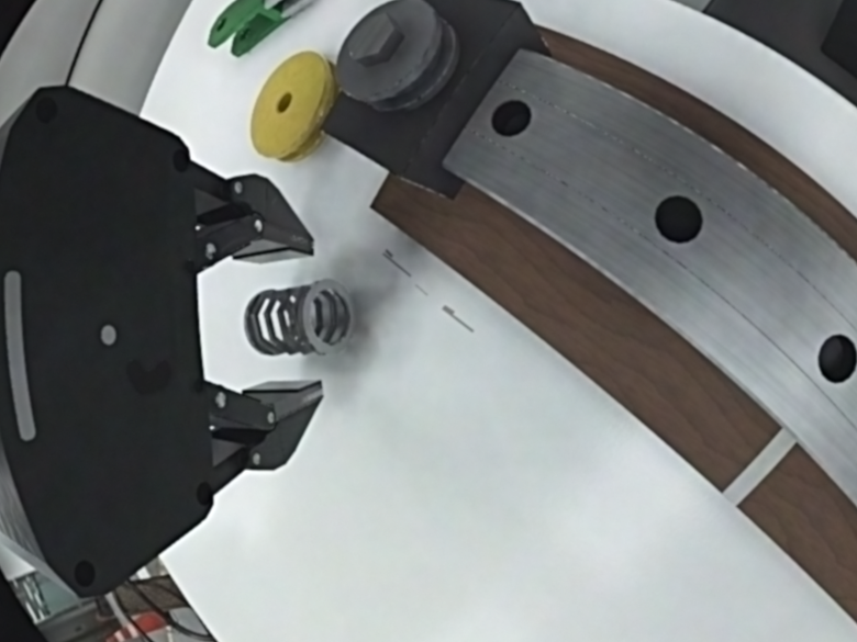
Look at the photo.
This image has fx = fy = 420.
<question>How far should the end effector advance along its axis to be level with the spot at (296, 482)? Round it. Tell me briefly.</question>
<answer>1 inch.</answer>
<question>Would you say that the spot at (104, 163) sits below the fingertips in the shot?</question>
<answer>No.</answer>
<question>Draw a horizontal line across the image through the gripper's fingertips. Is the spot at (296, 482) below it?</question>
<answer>Yes.</answer>
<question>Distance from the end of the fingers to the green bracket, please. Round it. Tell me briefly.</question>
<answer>8 inches in a straight line.</answer>
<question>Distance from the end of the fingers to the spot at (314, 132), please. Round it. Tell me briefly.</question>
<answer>Approximately 3 inches.</answer>
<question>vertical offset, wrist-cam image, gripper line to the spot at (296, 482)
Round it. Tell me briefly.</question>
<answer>I'd say 3 inches down.</answer>
